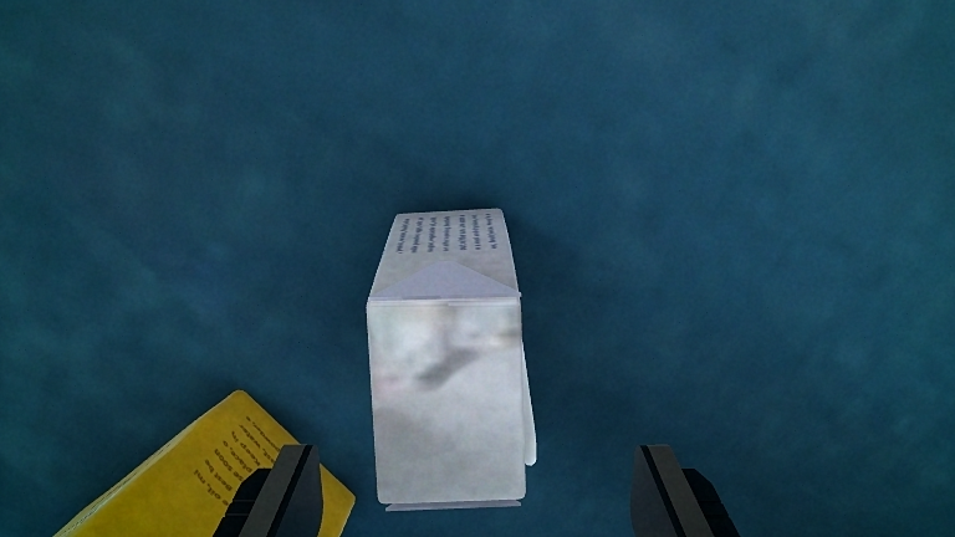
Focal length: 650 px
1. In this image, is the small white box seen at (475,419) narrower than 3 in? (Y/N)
Y
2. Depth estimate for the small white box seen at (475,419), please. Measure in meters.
0.177 m
